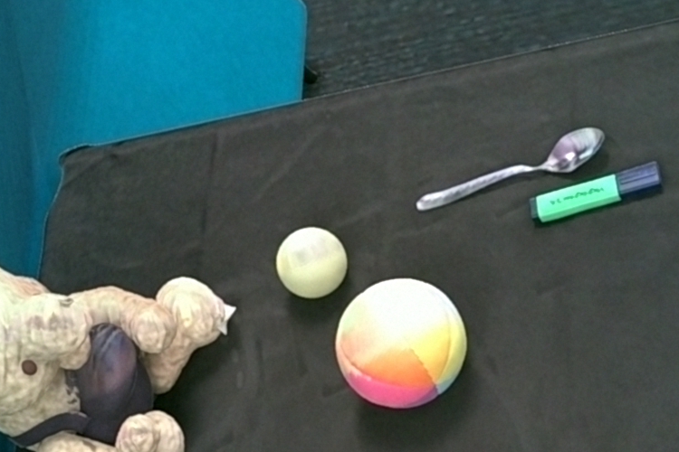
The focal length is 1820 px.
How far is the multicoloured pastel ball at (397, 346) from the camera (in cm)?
154.2
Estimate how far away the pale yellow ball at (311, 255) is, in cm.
163.8
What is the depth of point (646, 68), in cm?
165.8
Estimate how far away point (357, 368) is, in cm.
153.2
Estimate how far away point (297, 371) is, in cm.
165.6
